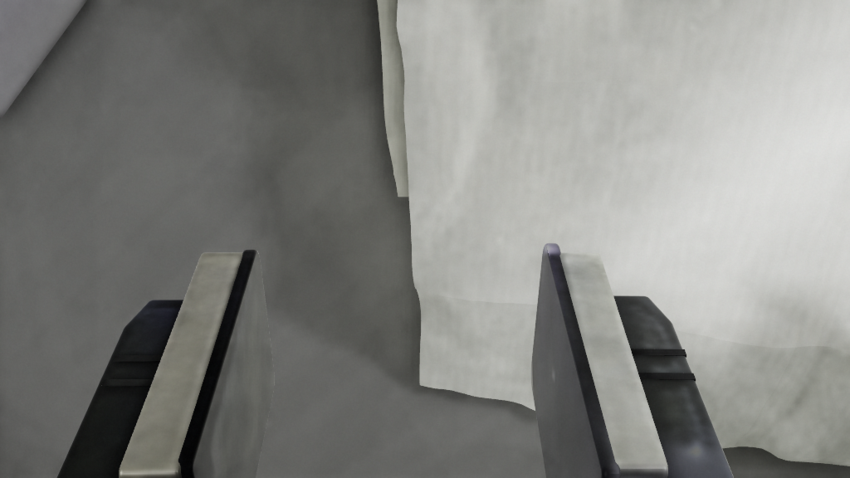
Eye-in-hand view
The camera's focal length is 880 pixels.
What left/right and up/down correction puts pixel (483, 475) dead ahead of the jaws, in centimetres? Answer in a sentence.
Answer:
Lining up the fingers on pixel (483, 475) means moving them 1.8 centimeters right and 10.8 centimeters down.
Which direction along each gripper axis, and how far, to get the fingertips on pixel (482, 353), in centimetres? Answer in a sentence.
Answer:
For the tool tip to get to pixel (482, 353), move it 1.5 centimeters right, 5.9 centimeters down and 6.4 centimeters forward.
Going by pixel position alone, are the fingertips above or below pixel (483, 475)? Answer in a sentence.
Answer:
In the picture, the fingertips are above pixel (483, 475).
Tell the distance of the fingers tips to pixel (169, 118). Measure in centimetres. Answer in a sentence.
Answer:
The Euclidean distance from the gripper fingertips to pixel (169, 118) is 10.7 centimeters.
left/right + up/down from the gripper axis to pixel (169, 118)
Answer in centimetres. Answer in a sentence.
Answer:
In the gripper's own frame, pointing the fingers straight at pixel (169, 118) calls for a shift of 5.4 centimeters left and 1.4 centimeters down.
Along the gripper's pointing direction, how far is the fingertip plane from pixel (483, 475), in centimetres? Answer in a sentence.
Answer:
In the pointing direction, the distance still to close between the jaws and pixel (483, 475) is 7.4 centimeters.
